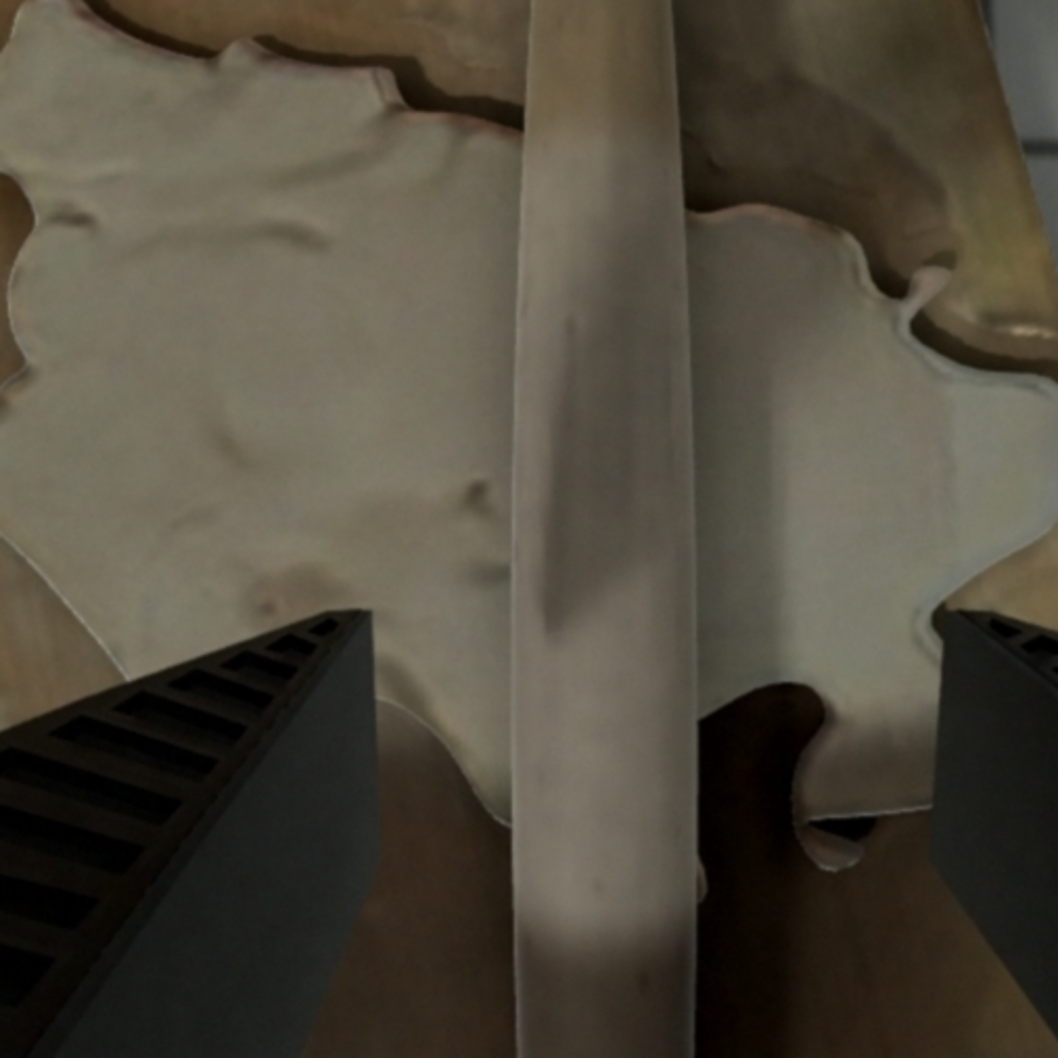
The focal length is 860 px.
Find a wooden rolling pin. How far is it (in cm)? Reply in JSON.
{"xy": [594, 210], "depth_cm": 11.3}
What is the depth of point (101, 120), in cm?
14.0
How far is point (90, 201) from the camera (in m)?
0.14
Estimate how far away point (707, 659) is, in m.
0.13
